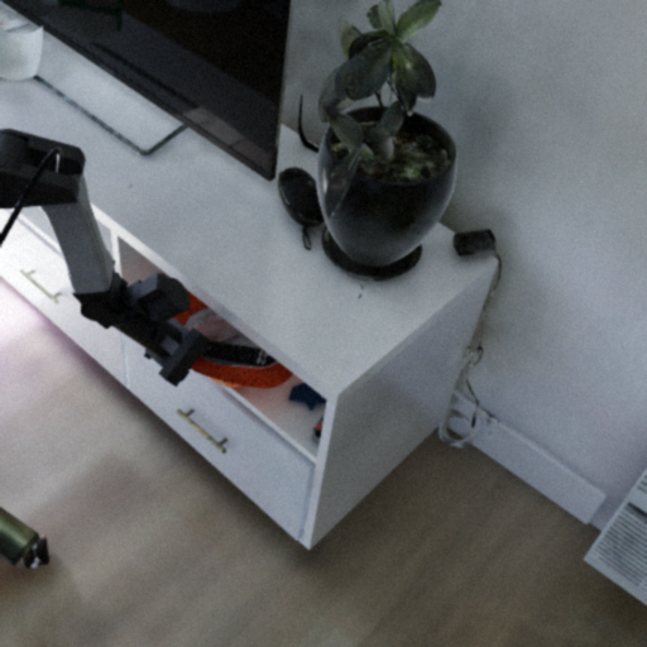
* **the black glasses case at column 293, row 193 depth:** 1.5 m
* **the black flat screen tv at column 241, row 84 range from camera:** 1.5 m
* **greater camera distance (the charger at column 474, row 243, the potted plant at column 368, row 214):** the charger
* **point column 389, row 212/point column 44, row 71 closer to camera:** point column 389, row 212
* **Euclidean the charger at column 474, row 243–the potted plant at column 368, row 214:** 0.3 m
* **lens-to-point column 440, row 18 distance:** 1.5 m
